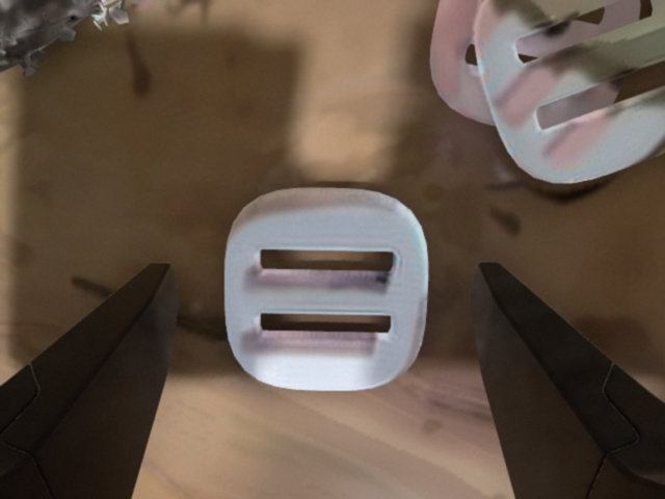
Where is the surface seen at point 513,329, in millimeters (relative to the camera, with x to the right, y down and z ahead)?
(29, 13, 99)

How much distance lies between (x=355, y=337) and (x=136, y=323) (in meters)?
0.05

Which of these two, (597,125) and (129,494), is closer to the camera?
(129,494)

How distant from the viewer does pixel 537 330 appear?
0.10 metres

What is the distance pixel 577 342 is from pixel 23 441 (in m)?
0.08

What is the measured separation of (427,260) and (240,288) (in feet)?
0.13

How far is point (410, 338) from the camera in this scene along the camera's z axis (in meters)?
0.13

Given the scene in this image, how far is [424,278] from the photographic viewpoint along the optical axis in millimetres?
132

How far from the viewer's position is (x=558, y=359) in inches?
3.56

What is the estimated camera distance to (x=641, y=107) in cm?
12.3

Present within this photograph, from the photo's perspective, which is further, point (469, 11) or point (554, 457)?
point (469, 11)

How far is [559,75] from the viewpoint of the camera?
0.12m

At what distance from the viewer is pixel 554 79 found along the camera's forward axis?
0.400 feet

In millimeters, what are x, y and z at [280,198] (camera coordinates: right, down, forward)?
(-11, -11, 129)

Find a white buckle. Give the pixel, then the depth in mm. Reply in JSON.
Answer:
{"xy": [528, 145], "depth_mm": 124}

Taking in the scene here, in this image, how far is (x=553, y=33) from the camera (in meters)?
0.13

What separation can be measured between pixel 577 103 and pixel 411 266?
1.88 inches

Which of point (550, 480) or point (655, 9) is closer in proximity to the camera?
point (550, 480)
